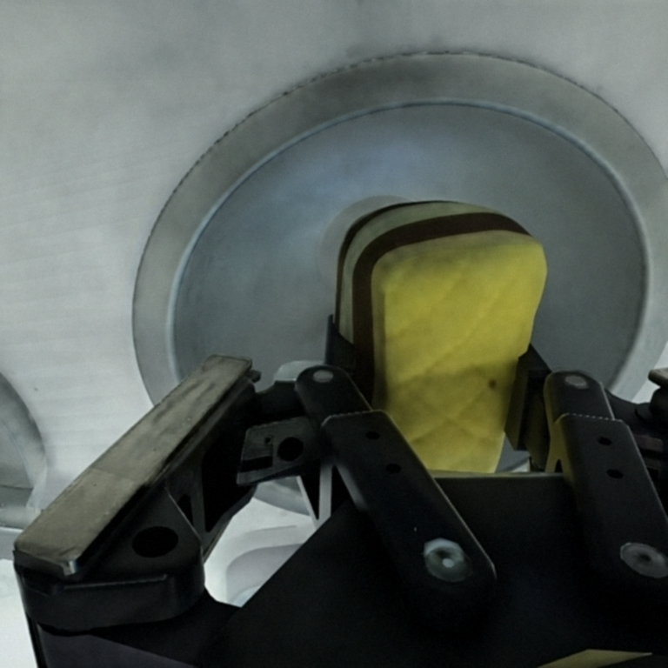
> Camera-to-surface at 90,73 range (inches)? Use a full sentence.
The distance between the camera and the surface at 90,73 comes out to 5.1 inches.
> For this image, determine the depth of the surface at 499,463. Answer in inches. Use a full sentence.
By my estimate, the surface at 499,463 is 8.6 inches from the camera.
> What's the depth to the surface at 90,245 (inches)? Tell me briefly.
The camera depth at the surface at 90,245 is 6.0 inches.
> Guess how far the surface at 5,637 is from the lens. Answer in inches. Use a full sentence.
By my estimate, the surface at 5,637 is 9.9 inches from the camera.
> What's the camera depth reading for the surface at 10,458 (inches)? Use a full sentence.
The surface at 10,458 lies at roughly 7.0 inches from the camera.
> Quick one: depth of the surface at 301,151 (inches)? Use a full sentence.
The surface at 301,151 lies at roughly 7.1 inches from the camera.
> What distance separates the surface at 5,637 from the surface at 90,245 (inches)? Use a full sentence.
The Euclidean distance from the surface at 5,637 to the surface at 90,245 measures 7.8 inches.
> What's the depth to the surface at 650,253 (inches)? Use a full sentence.
From where the picture was taken, the surface at 650,253 is about 6.5 inches away.
